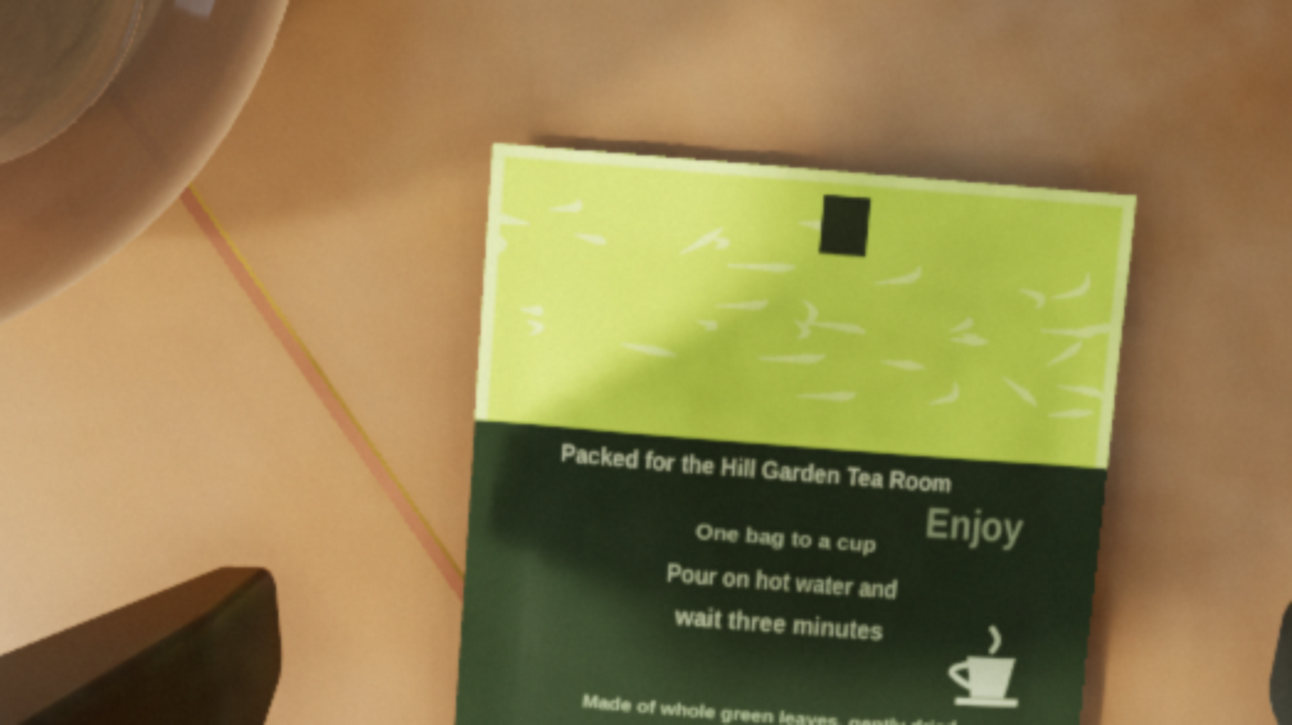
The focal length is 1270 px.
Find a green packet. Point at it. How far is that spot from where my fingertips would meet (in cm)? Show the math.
Where the fingertips would meet: pixel (776, 641), depth ≈ 11.0 cm
Green packet: pixel (723, 477), depth ≈ 12.7 cm
Ahead = object depth − fingertip depth = 12.7 − 11.0 = 1.7 cm
Right of the fingertips ≈ -0.4 cm
Down from the fingertips ≈ -1.3 cm
Total distance = √(ahead² + right² + down²) = √(1.7² + (-0.4)² + (-1.3)²) = 2.2 cm
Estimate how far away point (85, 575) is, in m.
0.13
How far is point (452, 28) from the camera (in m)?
0.13
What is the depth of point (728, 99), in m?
0.13
